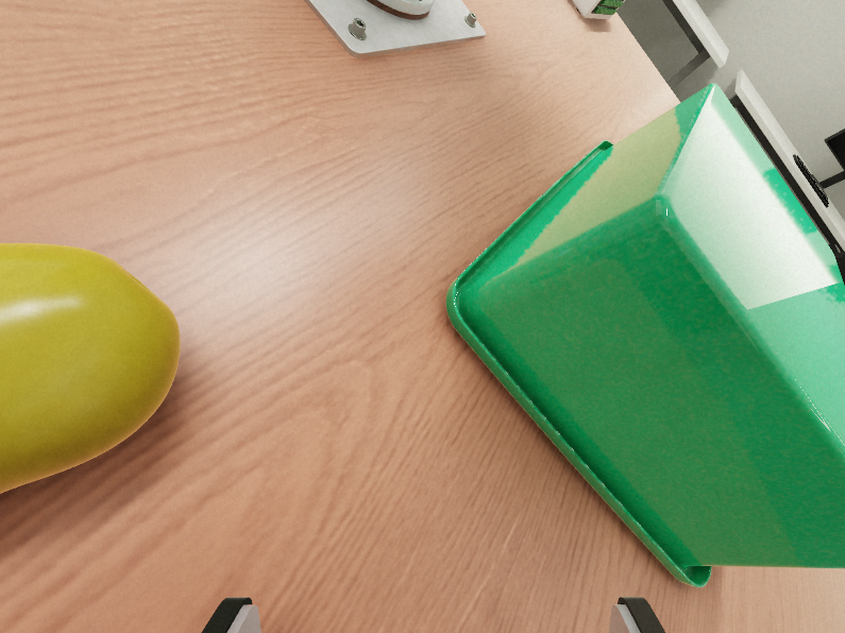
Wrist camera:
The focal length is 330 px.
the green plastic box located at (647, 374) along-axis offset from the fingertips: 9.9 cm
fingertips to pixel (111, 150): 22.6 cm
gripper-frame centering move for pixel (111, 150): left: 15.2 cm, up: 13.8 cm
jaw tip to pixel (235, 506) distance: 9.4 cm
